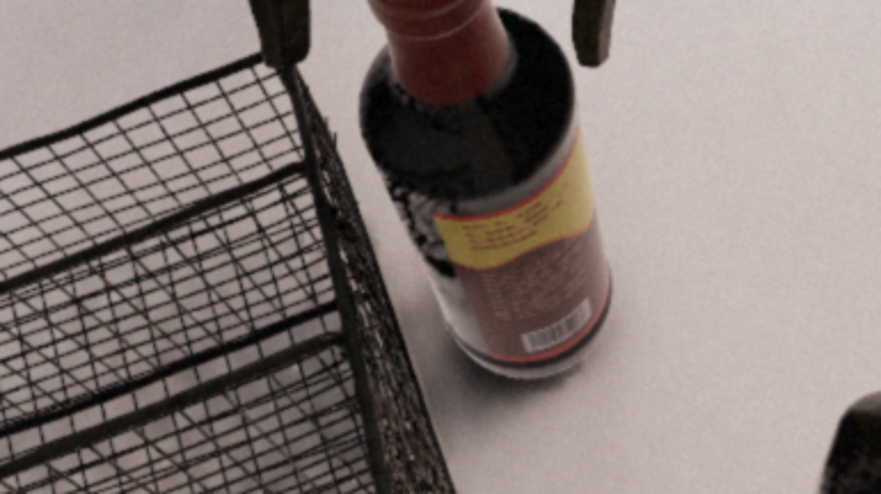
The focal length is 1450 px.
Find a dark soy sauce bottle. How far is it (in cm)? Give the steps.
Pixel: (497, 206)
Edges: (366, 147), (578, 107)
Size in the image = sqrt((578 - 366)^2 + (147 - 107)^2) = 216 px
Real size: about 6.0 cm
Depth = focal length * real size / size in the image = 1450 * 6.0 / 216 = 40.3 cm
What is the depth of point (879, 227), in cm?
53.3
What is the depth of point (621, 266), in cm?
55.3
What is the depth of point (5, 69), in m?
0.671
